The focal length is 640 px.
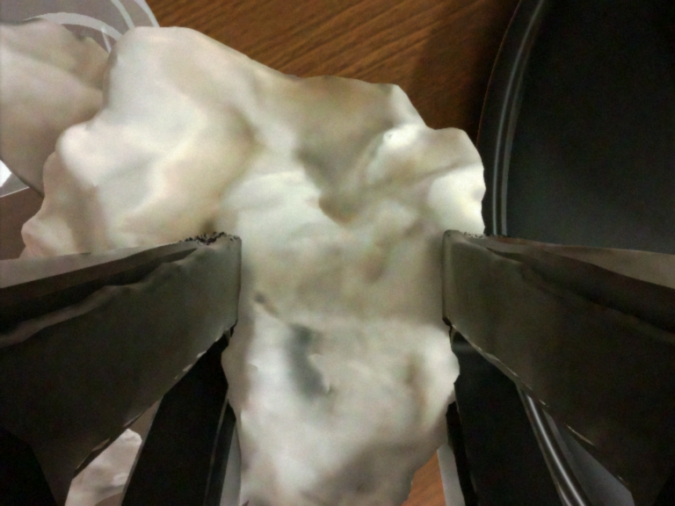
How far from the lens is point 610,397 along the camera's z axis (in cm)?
3.0

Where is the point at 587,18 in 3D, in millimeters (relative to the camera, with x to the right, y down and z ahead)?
(98, -92, 253)

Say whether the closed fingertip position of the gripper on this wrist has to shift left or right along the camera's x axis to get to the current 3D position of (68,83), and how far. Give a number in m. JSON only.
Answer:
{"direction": "left", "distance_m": 0.040}

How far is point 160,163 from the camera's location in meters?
0.07

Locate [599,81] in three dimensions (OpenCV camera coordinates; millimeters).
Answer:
(102, -67, 251)

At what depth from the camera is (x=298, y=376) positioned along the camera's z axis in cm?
6.5

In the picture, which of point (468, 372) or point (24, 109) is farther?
point (24, 109)

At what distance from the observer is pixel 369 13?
9.83 inches

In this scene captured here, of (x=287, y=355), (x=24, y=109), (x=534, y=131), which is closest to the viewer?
(x=287, y=355)

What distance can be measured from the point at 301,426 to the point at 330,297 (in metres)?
0.01

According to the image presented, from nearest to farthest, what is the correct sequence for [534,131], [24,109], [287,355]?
[287,355]
[24,109]
[534,131]

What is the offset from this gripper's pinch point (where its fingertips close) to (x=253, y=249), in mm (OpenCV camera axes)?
(-9, -4, -9)

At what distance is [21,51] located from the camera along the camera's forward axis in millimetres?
95

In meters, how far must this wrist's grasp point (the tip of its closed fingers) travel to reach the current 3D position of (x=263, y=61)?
0.18

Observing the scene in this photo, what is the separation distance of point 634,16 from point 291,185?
234 mm

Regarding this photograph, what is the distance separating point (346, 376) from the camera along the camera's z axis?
0.07 m

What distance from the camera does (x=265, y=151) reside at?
0.08 m

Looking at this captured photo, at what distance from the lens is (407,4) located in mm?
252

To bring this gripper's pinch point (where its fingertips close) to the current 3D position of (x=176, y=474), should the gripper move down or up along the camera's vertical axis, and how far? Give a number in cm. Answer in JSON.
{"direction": "down", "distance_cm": 1.6}

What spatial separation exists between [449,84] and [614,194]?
0.248 ft

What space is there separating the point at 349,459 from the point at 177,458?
0.02 meters

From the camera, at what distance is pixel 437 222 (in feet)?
0.22

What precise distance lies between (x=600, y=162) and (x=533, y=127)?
2.9cm

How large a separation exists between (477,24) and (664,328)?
24.9cm

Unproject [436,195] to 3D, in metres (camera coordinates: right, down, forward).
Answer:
(0.010, -0.006, 0.068)
